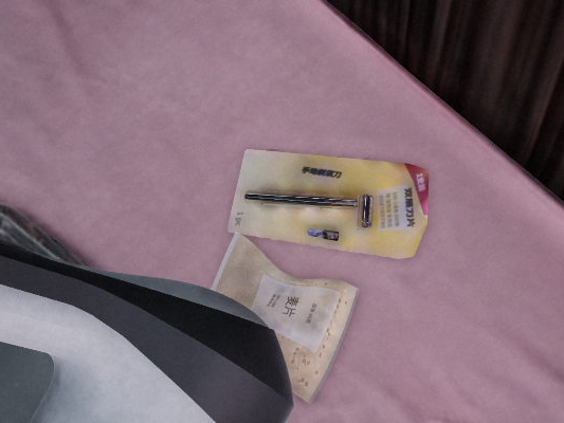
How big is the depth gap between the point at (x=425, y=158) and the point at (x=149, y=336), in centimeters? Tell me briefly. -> 49.3 cm, approximately.
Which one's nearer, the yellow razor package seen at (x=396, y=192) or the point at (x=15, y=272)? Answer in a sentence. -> Pretty sure it's the point at (x=15, y=272).
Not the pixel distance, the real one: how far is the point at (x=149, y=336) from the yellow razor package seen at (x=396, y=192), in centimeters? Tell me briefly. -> Straight line: 50.7 cm.
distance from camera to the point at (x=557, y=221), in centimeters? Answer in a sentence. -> That's 76.0 cm.
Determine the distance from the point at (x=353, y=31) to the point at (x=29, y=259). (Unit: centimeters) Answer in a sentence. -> It's about 63.5 cm.
